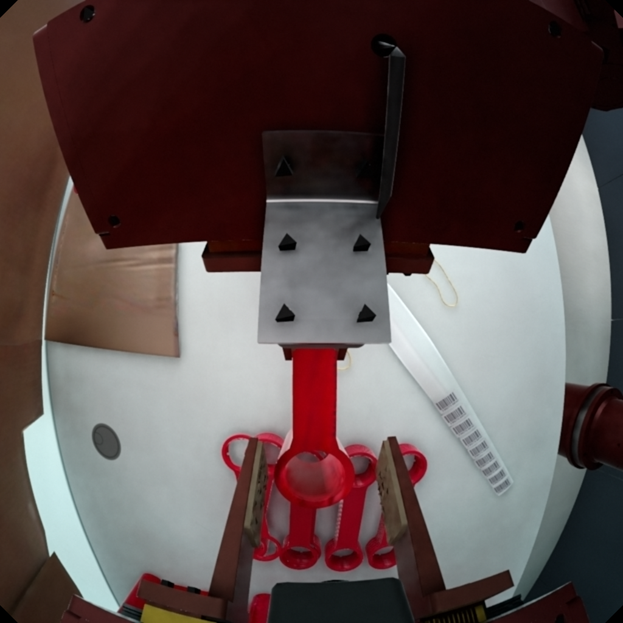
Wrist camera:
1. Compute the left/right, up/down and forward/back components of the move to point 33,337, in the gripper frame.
Using the gripper's own axes, the move from the fingertips to point 33,337 is 0.338 metres to the left, 0.027 metres down and 0.129 metres forward.
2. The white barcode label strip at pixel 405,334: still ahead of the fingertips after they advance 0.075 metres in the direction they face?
Yes
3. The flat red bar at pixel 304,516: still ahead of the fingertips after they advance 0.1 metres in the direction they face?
No
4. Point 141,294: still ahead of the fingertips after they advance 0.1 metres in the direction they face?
Yes
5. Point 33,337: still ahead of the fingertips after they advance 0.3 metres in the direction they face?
No
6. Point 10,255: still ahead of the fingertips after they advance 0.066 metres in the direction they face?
Yes
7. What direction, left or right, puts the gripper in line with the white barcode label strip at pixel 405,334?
Aligning the TCP with the white barcode label strip at pixel 405,334 requires a shift to the right.
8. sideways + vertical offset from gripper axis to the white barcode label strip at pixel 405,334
The sideways and vertical offset from the gripper's axis to the white barcode label strip at pixel 405,334 is 0.082 metres to the right and 0.027 metres down.
